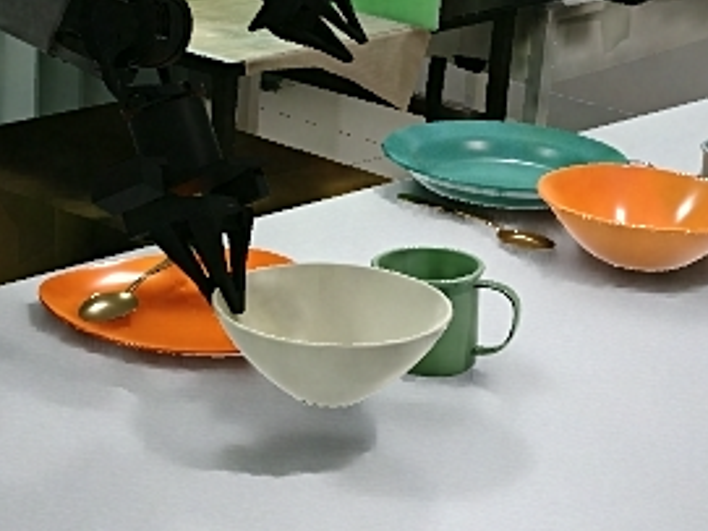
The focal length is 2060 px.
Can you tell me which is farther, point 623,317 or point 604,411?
point 623,317

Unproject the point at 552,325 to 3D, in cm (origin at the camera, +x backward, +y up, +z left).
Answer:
(-171.8, -5.0, -16.5)

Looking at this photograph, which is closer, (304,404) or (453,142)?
(304,404)

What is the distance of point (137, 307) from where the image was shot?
1681 mm

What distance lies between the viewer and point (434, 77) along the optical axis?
302.2 centimetres

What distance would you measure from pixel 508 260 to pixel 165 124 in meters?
0.506

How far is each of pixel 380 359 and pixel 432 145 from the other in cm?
77.7

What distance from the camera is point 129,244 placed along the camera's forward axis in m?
2.880

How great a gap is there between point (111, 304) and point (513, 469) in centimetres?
40.0

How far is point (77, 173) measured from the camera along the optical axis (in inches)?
123.10

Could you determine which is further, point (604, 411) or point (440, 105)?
point (440, 105)

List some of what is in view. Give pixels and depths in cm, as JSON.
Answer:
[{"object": "orange bowl", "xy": [654, 239], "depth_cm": 180.1}, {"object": "teal green plate", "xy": [466, 155], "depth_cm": 215.5}, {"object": "gold spoon", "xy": [529, 239], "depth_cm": 192.7}]

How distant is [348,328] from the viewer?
1.513m

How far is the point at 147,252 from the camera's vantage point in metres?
1.820

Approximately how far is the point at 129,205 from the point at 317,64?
1.295 metres

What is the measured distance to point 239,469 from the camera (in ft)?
4.605

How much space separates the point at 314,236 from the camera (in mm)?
1896

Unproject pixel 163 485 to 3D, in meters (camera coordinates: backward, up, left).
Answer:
(-1.371, -0.147, 0.127)
